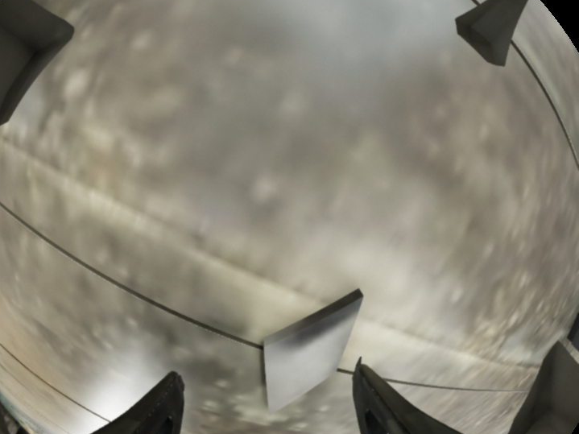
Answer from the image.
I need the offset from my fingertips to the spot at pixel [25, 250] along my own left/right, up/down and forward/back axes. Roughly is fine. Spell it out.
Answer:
thirteen centimetres to the left; five centimetres up; two centimetres forward
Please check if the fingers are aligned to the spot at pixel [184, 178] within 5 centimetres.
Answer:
no
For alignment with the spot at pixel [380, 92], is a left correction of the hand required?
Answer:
no
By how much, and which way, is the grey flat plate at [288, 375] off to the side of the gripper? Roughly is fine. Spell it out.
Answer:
one centimetre to the right
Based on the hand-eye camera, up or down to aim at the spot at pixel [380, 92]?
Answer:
up
